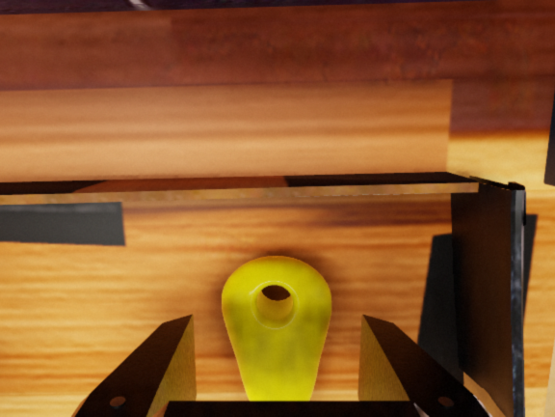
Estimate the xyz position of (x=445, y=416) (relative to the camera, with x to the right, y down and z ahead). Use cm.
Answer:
(2.8, 3.5, 6.7)

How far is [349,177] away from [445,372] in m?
0.053

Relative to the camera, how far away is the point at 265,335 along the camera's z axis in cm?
11.0

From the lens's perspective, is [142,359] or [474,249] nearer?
[142,359]

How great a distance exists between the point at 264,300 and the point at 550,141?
0.310 feet

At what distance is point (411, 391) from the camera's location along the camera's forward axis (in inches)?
2.89

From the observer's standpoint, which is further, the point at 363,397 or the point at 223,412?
the point at 363,397

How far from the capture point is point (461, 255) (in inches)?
4.62

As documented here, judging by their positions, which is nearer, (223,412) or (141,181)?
(223,412)

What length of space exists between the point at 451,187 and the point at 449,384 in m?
0.046

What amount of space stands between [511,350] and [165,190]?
0.095m

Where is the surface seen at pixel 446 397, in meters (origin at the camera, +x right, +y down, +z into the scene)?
(0.030, 0.034, 0.072)

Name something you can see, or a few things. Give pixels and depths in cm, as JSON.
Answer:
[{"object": "low brown wall", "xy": [56, 191], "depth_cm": 9.8}, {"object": "knife", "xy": [289, 338], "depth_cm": 11.0}]

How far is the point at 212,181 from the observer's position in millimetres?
107

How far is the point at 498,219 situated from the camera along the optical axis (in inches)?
3.82

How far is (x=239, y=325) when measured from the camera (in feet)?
0.367

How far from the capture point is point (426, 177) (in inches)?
4.22

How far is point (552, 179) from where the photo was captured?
11.4 cm
